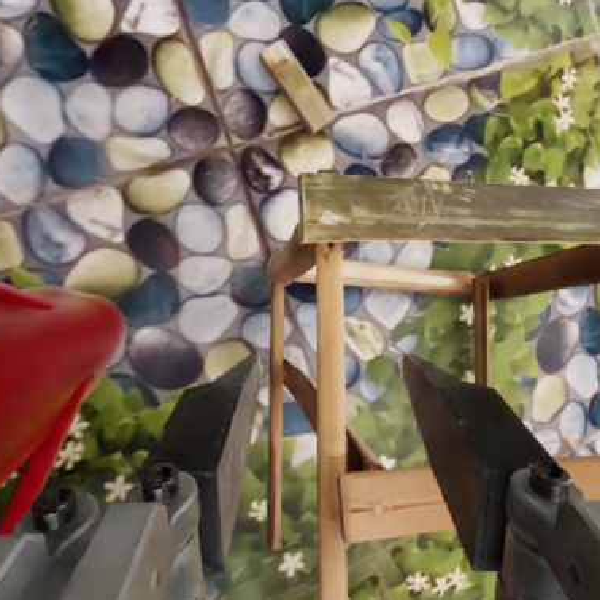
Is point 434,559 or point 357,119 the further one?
point 434,559

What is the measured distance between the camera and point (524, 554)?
0.204ft

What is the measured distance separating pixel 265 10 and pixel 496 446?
0.40 m

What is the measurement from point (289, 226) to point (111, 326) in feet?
0.54

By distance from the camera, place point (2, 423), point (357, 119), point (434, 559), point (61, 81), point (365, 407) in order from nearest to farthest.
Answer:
point (2, 423)
point (61, 81)
point (357, 119)
point (365, 407)
point (434, 559)

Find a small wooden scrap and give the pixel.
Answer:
[308,97]

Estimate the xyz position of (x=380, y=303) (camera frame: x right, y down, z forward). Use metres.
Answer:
(0.076, 0.003, 0.401)

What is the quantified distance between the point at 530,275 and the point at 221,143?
0.28 m

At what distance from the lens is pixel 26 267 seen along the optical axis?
0.33 metres

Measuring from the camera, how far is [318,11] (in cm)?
36.4

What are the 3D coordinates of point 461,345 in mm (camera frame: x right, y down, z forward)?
(160, 44, 424)

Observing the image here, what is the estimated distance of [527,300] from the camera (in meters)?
0.44

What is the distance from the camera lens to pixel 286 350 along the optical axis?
0.39 metres

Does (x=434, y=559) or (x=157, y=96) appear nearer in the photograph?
(x=157, y=96)

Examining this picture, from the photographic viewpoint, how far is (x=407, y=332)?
0.41m

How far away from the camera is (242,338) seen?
37.6 cm

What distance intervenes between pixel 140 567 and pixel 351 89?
40.2 centimetres

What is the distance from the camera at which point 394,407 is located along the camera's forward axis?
1.357 feet
